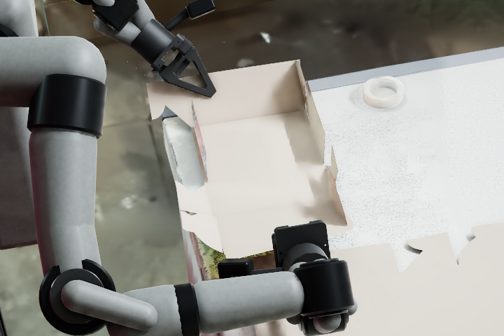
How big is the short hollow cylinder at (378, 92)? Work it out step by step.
Actual size ≈ 6.2 cm
Edge pixels: (362, 92), (403, 92)
Size in the image = 403 − 362 = 41 px
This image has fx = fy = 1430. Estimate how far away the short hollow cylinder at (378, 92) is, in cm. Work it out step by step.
Distance = focal length × actual size ÷ size in the image = 1430 × 6.2 ÷ 41 = 216.2 cm
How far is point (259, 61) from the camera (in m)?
3.712
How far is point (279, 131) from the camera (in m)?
2.174
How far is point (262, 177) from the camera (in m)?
2.102
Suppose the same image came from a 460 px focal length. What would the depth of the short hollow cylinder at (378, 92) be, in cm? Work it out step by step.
Distance = focal length × actual size ÷ size in the image = 460 × 6.2 ÷ 41 = 69.6 cm
